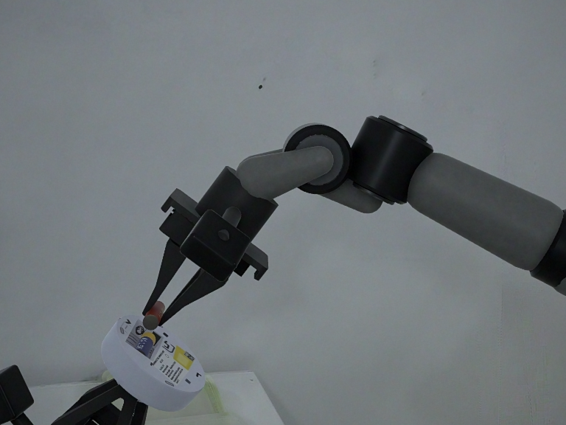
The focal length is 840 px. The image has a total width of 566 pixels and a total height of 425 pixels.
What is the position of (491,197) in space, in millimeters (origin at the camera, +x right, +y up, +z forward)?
(170, 12, 679)

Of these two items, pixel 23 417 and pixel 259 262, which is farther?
pixel 23 417

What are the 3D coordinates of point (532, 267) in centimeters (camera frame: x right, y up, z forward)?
(20.5, -4.5, 68.6)

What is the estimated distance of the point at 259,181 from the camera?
2.244ft

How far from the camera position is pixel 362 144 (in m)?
0.698

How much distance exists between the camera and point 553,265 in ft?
2.202

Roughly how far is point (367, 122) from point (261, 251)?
15.1 cm

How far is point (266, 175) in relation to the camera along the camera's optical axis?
682 millimetres

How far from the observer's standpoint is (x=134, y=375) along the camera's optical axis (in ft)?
2.283

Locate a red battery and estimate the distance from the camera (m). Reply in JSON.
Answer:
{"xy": [149, 319], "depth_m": 0.705}

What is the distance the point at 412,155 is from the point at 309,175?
8.7 centimetres

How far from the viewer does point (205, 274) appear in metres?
0.693

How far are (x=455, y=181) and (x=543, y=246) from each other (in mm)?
87

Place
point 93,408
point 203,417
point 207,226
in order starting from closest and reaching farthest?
point 207,226
point 93,408
point 203,417

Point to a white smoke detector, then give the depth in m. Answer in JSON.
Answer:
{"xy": [170, 371], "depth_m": 0.722}

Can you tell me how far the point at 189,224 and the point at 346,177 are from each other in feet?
0.443

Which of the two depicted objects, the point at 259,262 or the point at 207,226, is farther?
the point at 259,262

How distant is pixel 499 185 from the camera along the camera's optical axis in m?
0.686

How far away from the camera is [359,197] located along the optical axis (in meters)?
0.707
